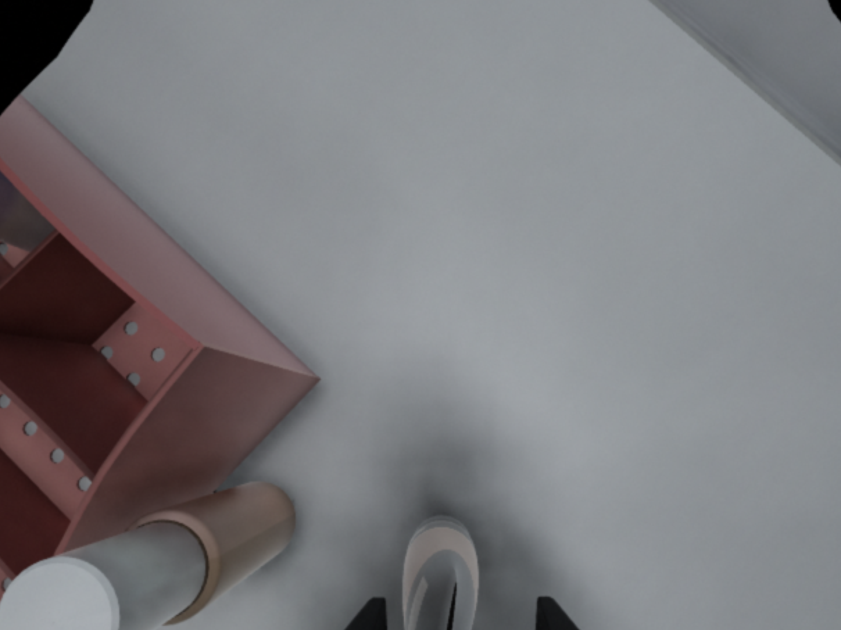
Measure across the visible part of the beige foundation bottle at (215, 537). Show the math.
Physical size ≈ 2.9 cm
Opposite edges: (199, 496), (235, 585)
Size in the image = √((235 − 199)² + (585 − 496)²) = 96 px
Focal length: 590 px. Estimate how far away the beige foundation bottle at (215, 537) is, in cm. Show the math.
Depth = focal length × physical size / size in the image = 590 × 2.9 / 96 = 17.8 cm
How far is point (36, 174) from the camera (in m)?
0.153
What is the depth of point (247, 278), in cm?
24.9
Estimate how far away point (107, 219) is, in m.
0.176
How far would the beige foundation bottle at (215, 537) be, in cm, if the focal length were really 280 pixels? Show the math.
Depth = focal length × physical size / size in the image = 280 × 2.9 / 96 = 8.5 cm
